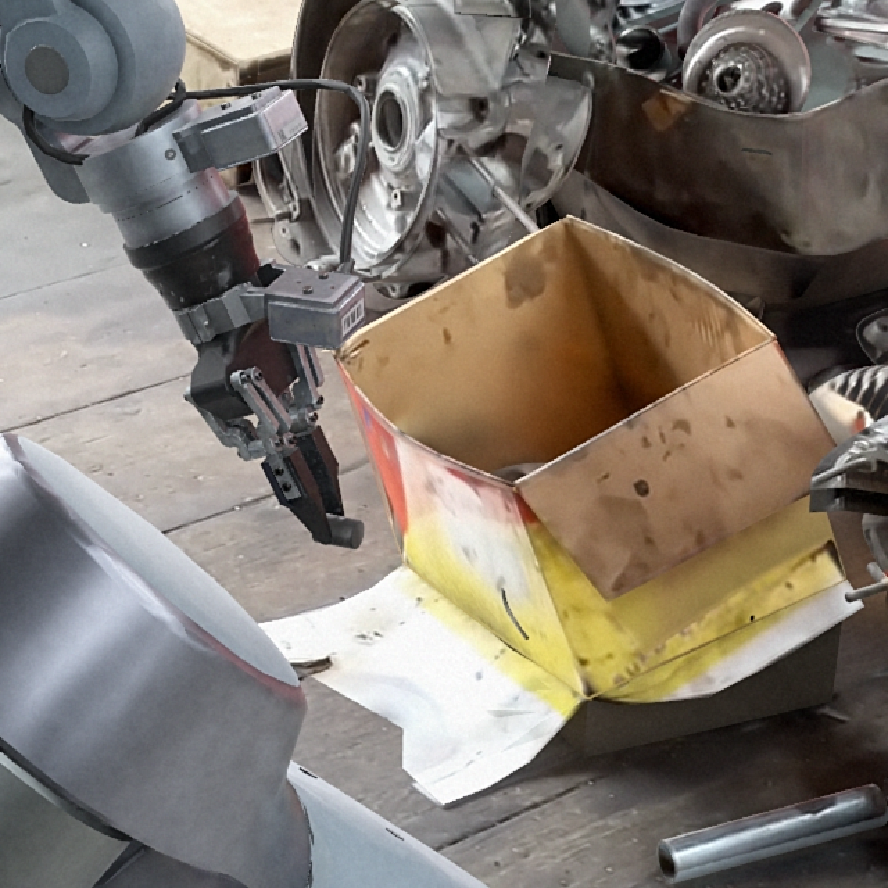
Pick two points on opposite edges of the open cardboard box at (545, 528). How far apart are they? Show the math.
Real size ~ 32.5 cm
Edge pixels: (475, 265), (605, 753)
Apparent size = sqrt((605 - 475)**2 + (753 - 265)**2) = 505 px
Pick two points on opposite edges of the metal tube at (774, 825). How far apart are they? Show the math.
Real size ~ 2.5 cm
Edge pixels: (770, 810), (782, 853)
Apparent size = sqrt((782 - 770)**2 + (853 - 810)**2) = 45 px
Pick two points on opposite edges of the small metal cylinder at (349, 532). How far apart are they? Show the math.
Real size ~ 1.9 cm
Edge pixels: (330, 529), (363, 535)
Apparent size = sqrt((363 - 330)**2 + (535 - 529)**2) = 34 px
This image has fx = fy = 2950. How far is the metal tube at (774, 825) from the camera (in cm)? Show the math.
Distance from the camera = focal length * real size / apparent size = 2950 * 2.5 / 45 = 163.9 cm
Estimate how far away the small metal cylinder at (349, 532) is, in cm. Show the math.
Distance from the camera = focal length * real size / apparent size = 2950 * 1.9 / 34 = 164.9 cm
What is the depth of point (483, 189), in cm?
207.5
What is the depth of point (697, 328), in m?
1.809
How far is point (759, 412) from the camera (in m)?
1.697
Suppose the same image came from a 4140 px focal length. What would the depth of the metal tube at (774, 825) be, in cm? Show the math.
Distance from the camera = focal length * real size / apparent size = 4140 * 2.5 / 45 = 230.0 cm
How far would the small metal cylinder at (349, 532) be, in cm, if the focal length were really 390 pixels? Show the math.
Distance from the camera = focal length * real size / apparent size = 390 * 1.9 / 34 = 21.8 cm
